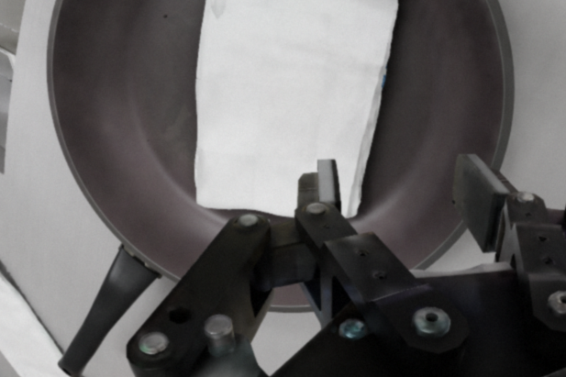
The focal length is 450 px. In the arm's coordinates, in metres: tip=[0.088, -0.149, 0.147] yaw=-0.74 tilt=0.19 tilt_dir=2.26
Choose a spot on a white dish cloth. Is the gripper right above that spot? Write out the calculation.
White dish cloth: pixel (318, 44)
Where the gripper would land: (392, 96)
Offset right in the picture ~ -0.047 m
Offset up in the picture ~ 0.038 m
Picture right, in the arm's axes = (cos(yaw), sin(yaw)) = (cos(-0.74), sin(-0.74)) = (0.738, -0.674)
Picture up, in the arm's axes = (-sin(yaw), cos(yaw)) = (0.674, 0.738)
Move = offset right * picture right + offset up * picture up = -0.047 * (0.738, -0.674) + 0.038 * (0.674, 0.738) = (-0.009, 0.060) m
Goal = tip + move = (0.088, -0.149) + (-0.009, 0.060) = (0.079, -0.089) m
Distance to move = sqrt((-0.009)**2 + 0.060**2) = 0.061 m
Lined up (within 0.02 m)? 0.061 >= 0.02, so no
